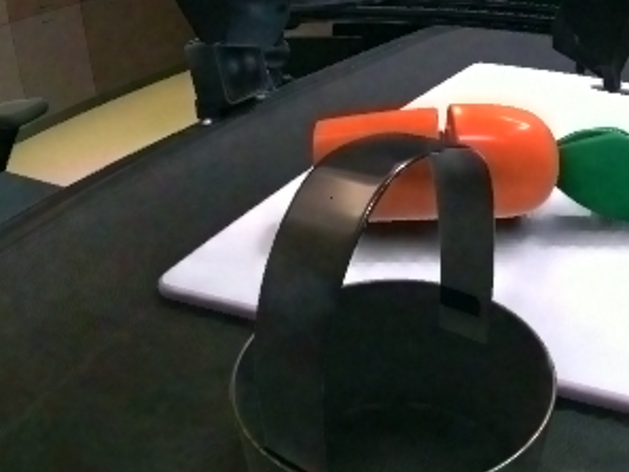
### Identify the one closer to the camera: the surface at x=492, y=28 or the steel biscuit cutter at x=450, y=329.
The steel biscuit cutter at x=450, y=329.

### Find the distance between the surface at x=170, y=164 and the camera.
310 mm.

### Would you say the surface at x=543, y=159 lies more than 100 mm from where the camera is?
Yes.

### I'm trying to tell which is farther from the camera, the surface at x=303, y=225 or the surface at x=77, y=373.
The surface at x=77, y=373.

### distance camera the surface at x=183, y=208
255 mm.

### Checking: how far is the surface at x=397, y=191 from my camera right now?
186 mm.

